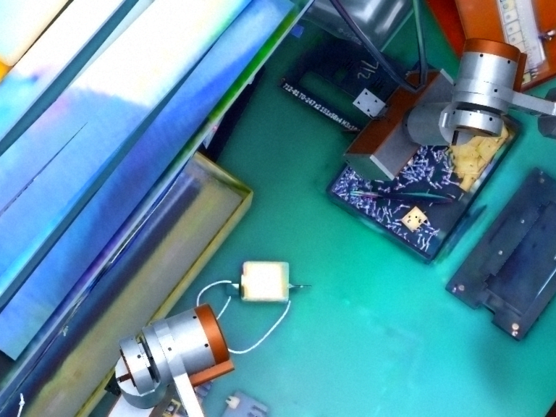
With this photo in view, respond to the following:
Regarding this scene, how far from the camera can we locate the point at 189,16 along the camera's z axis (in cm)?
185.3

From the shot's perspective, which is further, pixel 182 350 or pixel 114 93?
pixel 114 93

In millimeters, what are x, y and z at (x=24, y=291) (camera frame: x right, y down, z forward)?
(-287, 94, 1765)

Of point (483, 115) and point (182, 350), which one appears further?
point (483, 115)

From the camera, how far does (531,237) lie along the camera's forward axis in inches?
83.03

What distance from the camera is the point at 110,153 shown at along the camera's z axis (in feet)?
5.91

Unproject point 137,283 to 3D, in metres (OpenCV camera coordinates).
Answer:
(-0.183, 0.098, 2.048)

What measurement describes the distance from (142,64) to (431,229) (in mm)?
499

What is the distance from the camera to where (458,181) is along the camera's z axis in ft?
6.98

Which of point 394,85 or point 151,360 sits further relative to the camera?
point 394,85

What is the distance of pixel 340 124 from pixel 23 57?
48.2cm

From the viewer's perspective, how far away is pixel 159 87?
1827mm

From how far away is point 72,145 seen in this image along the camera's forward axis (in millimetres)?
1803

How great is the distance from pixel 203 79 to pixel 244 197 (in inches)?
11.28

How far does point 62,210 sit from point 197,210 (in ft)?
1.05

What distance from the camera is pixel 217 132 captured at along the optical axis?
84.50 inches

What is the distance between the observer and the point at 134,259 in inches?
80.98

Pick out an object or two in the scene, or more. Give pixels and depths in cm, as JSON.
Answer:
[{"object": "long flat shiny strip", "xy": [3, 103], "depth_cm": 182.8}]
